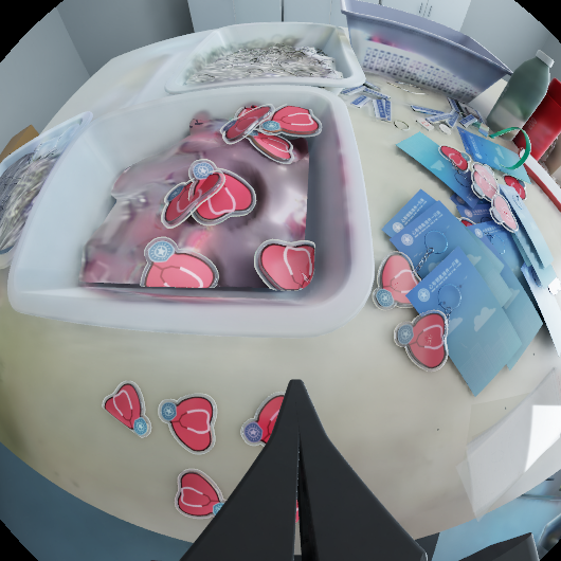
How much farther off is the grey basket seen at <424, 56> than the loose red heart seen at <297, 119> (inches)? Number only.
3.4

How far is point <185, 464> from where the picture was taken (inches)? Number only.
6.8

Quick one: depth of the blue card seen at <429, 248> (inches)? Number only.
8.8

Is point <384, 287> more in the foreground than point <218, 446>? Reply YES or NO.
NO

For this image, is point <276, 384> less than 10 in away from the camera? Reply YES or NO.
YES

